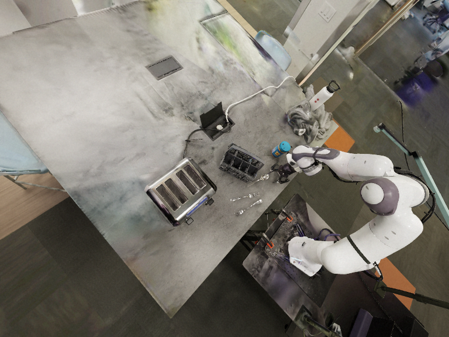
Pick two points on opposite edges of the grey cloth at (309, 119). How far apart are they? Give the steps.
True span ≈ 35.9 cm
Opposite edges: (298, 102), (323, 139)
Apparent span = √((323 - 298)² + (139 - 102)²) = 45 px
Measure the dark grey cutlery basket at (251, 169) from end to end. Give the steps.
True span ≈ 23.2 cm
Opposite edges: (224, 154), (258, 172)
Apparent span = √((258 - 224)² + (172 - 154)²) = 38 px
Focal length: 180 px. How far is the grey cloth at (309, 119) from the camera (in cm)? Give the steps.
Distance = focal length × true span / apparent span = 180 × 35.9 / 45 = 143.6 cm
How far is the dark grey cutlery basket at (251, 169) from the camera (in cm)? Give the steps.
Distance = focal length × true span / apparent span = 180 × 23.2 / 38 = 109.9 cm
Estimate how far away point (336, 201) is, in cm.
250.7
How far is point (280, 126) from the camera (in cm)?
139.0
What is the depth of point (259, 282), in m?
0.988
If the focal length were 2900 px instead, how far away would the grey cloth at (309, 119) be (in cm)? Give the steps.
Distance = focal length × true span / apparent span = 2900 × 35.9 / 45 = 2313.6 cm
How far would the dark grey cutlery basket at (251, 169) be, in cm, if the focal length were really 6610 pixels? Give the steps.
Distance = focal length × true span / apparent span = 6610 × 23.2 / 38 = 4035.6 cm
